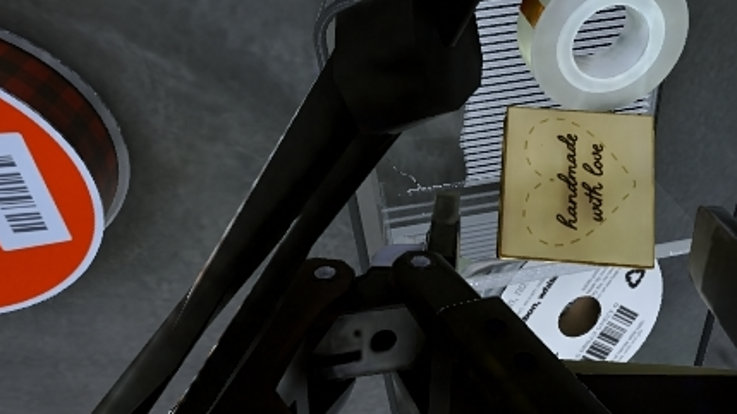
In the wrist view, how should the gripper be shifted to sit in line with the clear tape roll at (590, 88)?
Right: 0.4 inches, up: 1.2 inches
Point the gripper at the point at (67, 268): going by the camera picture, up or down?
Down
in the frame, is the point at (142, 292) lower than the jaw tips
Yes
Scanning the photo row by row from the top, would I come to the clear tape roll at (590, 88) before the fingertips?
Yes
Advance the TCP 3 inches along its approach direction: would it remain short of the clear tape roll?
No
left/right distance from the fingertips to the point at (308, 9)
Left: 3.3 inches
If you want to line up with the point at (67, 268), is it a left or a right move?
Left
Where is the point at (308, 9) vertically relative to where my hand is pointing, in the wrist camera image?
Up: 2.3 inches
